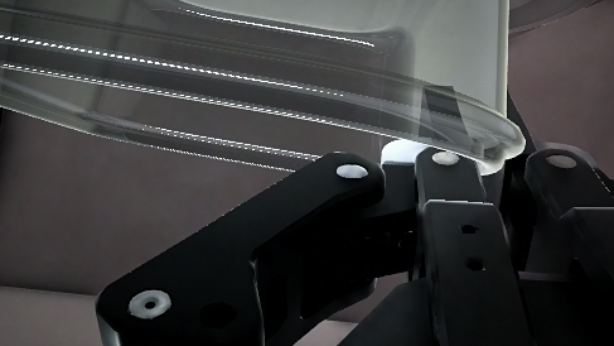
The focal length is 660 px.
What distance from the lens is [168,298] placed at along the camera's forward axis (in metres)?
0.09

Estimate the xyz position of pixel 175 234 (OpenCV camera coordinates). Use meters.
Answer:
(-0.088, 0.041, 0.442)

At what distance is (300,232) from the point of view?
0.11 metres

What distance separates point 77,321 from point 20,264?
0.301 feet

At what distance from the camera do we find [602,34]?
33.3cm

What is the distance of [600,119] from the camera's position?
32.4cm

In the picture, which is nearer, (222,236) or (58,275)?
(222,236)

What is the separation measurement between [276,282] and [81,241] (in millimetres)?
351

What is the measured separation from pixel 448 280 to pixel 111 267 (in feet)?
1.25

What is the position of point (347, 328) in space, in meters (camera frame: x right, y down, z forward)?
(0.027, 0.105, 0.441)

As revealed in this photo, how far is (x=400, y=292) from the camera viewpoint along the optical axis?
0.322ft

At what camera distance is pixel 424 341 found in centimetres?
8.7

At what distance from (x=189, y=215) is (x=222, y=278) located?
0.36 m

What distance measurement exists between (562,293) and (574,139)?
27.0 cm

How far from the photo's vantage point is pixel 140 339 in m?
0.09

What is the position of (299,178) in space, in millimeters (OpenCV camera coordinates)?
(-1, 1, 118)

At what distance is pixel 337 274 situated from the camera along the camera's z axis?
0.13 metres

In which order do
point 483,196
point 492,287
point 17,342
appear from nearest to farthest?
point 492,287, point 483,196, point 17,342

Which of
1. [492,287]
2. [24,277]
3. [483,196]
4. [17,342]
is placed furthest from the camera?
[24,277]

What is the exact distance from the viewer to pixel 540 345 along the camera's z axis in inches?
3.40

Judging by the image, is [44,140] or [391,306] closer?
[391,306]

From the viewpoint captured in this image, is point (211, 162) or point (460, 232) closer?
point (460, 232)
